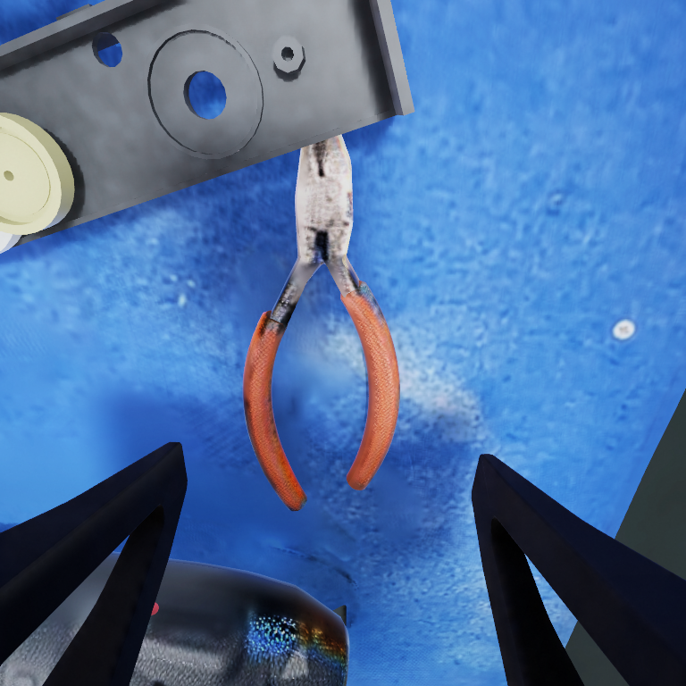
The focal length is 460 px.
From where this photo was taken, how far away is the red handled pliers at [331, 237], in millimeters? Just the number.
118
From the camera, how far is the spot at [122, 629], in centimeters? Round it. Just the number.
9
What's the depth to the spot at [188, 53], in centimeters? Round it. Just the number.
9
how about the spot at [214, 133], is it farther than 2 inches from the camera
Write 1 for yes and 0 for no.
1
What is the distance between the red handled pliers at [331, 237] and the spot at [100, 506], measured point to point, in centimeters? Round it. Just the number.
8
